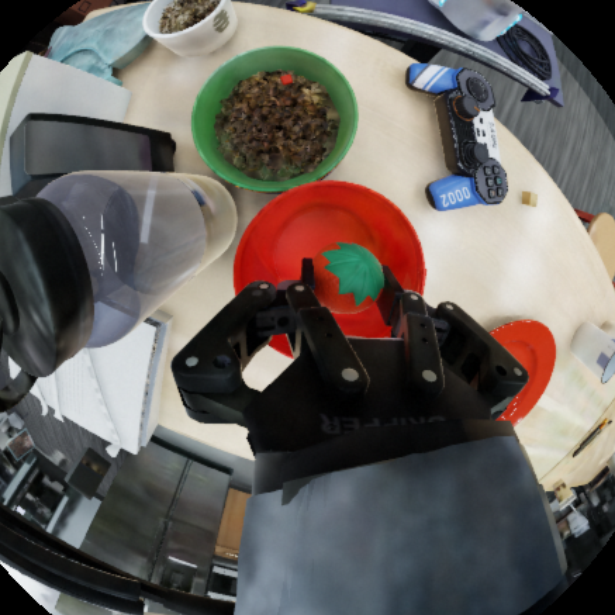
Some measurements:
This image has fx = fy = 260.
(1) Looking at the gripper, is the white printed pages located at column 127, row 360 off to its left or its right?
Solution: Left.
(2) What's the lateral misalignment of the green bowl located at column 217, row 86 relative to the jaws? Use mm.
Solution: Left 92mm.
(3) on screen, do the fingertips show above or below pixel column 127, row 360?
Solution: Above.
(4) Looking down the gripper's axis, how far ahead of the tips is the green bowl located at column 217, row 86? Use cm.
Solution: 6.5cm.
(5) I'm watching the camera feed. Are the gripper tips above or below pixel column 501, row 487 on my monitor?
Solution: Above.
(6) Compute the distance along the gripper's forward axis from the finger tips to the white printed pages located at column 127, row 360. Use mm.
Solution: 27mm.
